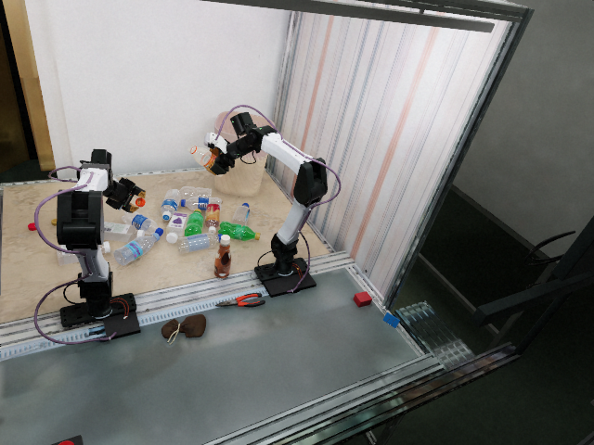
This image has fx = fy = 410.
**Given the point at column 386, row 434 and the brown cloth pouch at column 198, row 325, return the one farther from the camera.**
point at column 386, row 434

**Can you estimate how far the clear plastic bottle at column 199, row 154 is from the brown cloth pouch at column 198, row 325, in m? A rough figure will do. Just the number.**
0.6

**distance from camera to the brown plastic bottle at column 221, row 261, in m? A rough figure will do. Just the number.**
1.4

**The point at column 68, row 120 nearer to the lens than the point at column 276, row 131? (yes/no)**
no

